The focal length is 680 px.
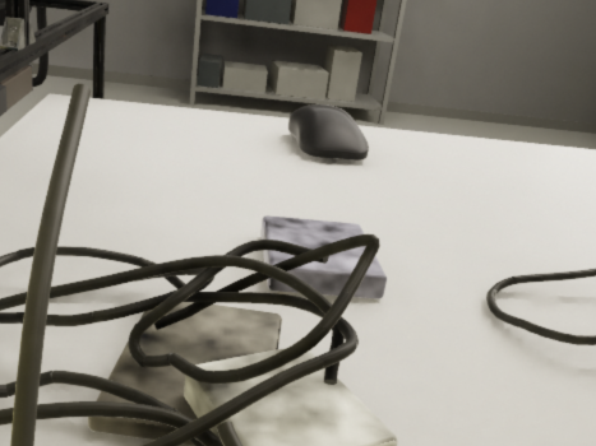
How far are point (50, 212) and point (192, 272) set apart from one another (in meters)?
0.166

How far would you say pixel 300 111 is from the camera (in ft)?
2.062

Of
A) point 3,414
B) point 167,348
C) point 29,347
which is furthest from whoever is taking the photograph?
point 167,348

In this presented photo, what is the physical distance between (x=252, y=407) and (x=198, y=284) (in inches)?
2.18

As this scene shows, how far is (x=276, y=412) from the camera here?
0.704ft

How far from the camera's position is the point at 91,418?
8.64 inches

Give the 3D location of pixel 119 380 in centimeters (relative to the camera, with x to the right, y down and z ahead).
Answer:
(-6.4, 5.6, 23.8)

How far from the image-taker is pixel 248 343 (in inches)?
10.78

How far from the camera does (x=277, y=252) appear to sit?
0.350m

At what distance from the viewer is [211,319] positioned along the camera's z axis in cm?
28.8

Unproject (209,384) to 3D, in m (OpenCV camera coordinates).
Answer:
(-0.029, 0.054, 0.224)

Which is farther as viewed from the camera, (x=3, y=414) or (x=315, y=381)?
(x=315, y=381)

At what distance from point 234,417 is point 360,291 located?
5.70 inches

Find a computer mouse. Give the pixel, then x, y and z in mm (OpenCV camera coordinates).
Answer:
[331,121], at (29, -89, 599)

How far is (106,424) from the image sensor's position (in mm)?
219

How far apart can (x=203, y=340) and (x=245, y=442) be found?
0.078 metres

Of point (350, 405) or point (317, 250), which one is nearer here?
point (350, 405)

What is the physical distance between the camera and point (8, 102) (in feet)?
2.143
